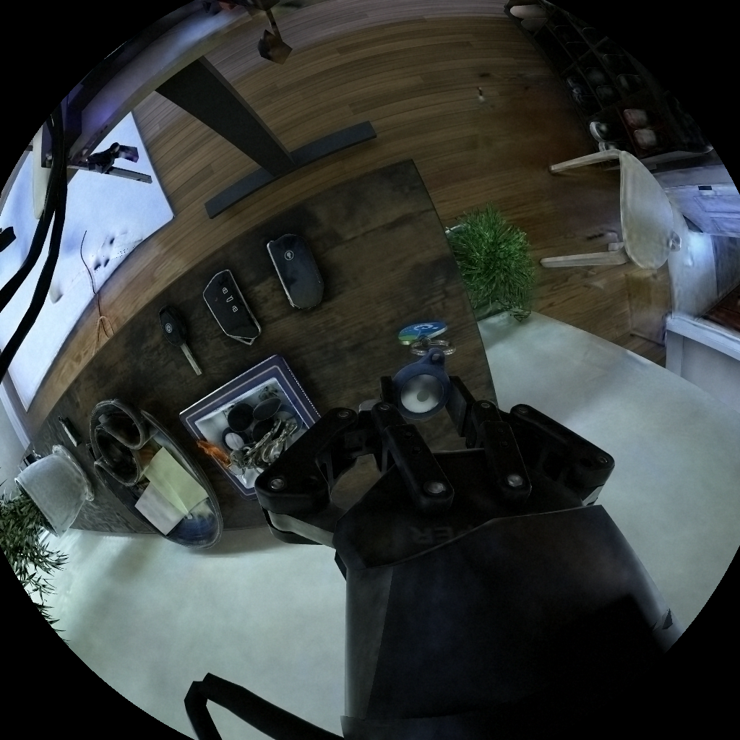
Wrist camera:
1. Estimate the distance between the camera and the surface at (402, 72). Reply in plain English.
Maybe 25.6 inches.
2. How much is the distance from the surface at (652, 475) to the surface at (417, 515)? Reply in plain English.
Somewhere around 12.9 inches.
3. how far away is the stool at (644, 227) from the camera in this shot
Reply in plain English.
About 16.6 inches from the camera.
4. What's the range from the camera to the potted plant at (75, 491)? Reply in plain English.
The camera is 13.2 inches from the potted plant at (75, 491).
